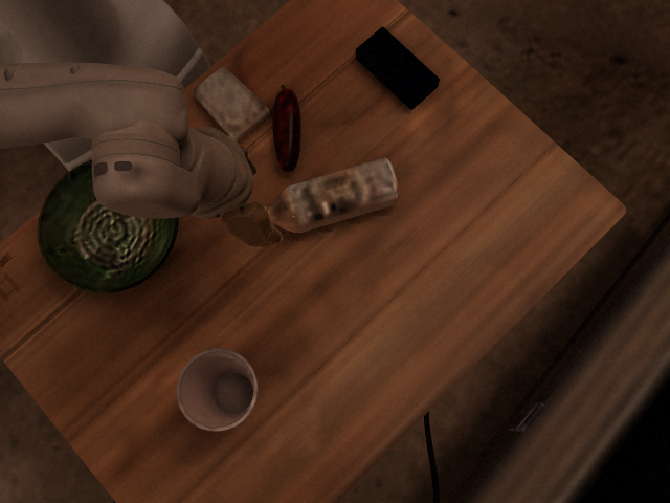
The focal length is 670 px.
From the viewpoint of this photo, the bottle @ column 300, row 201 is 92.8 centimeters away.
In this photo, of the spot at column 490, row 356 and the white sponge @ column 238, row 107, the one closer to the camera is the white sponge @ column 238, row 107.
A straight line from the cup @ column 218, row 389 to the spot at column 240, row 290 would be 14.1 centimeters long.
